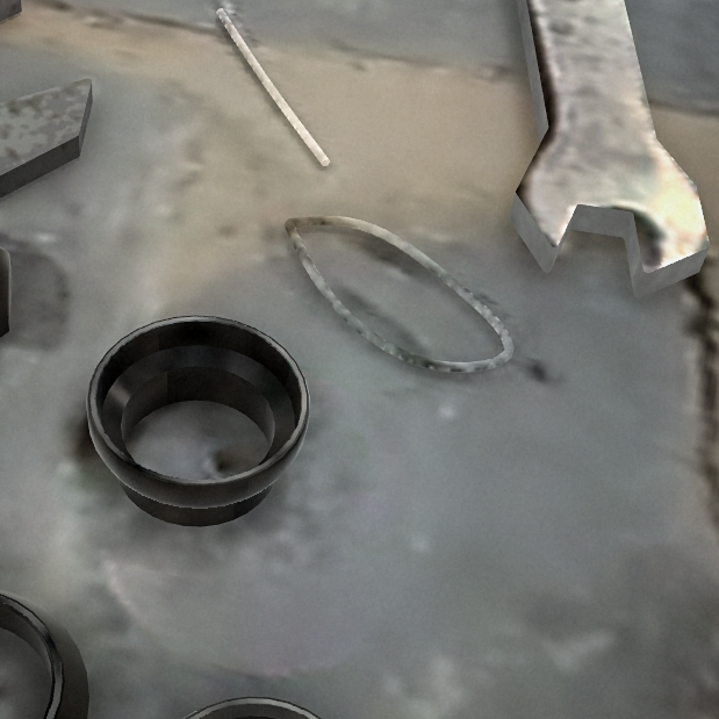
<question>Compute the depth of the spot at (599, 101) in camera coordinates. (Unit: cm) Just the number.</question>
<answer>32.4</answer>
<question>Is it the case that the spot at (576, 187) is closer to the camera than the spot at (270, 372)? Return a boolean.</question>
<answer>False</answer>
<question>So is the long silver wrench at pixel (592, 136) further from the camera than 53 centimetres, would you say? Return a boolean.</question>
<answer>False</answer>
